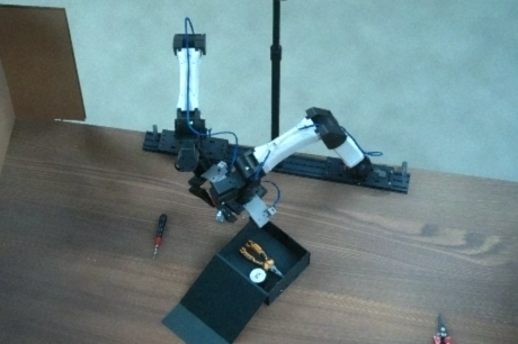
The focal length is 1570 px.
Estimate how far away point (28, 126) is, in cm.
478.9
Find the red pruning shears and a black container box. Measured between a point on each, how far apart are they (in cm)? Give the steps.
Red pruning shears: at (437, 336), depth: about 440.5 cm
Black container box: at (202, 326), depth: about 446.4 cm
Gap across the image: about 65.7 cm
Depth gap = 446.4 - 440.5 = 5.9 cm
Total distance = sqrt(gap across the image^2 + depth gap^2) = sqrt(65.7^2 + 5.9^2) = 66.0 cm
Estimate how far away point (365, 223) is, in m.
4.581
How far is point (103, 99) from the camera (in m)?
5.680
